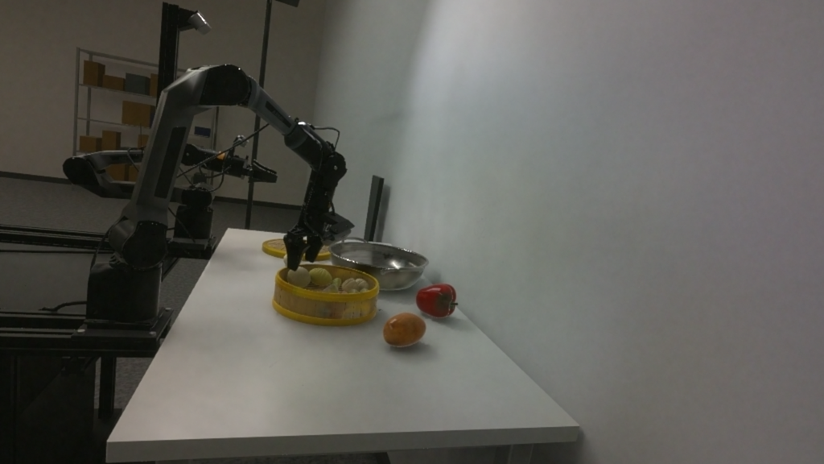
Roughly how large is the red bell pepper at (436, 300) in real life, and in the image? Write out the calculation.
Real span: about 9.0 cm
Edge pixels: (416, 305), (456, 297)
Apparent span = sqrt((456 - 416)^2 + (305 - 297)^2) = 41 px
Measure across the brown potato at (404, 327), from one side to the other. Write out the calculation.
Real span: about 6.1 cm
Edge pixels: (404, 312), (404, 346)
Apparent span = 346 - 312 = 34 px
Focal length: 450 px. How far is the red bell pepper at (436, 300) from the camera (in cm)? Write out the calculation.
Depth = focal length * real span / apparent span = 450 * 9.0 / 41 = 98.8 cm
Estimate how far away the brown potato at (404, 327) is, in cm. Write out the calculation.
Depth = focal length * real span / apparent span = 450 * 6.1 / 34 = 80.7 cm
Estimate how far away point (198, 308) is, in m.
0.864
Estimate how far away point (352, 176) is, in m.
2.892
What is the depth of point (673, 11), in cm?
58.1
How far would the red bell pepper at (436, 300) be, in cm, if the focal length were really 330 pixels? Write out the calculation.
Depth = focal length * real span / apparent span = 330 * 9.0 / 41 = 72.4 cm
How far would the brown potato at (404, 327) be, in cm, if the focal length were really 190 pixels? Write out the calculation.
Depth = focal length * real span / apparent span = 190 * 6.1 / 34 = 34.1 cm
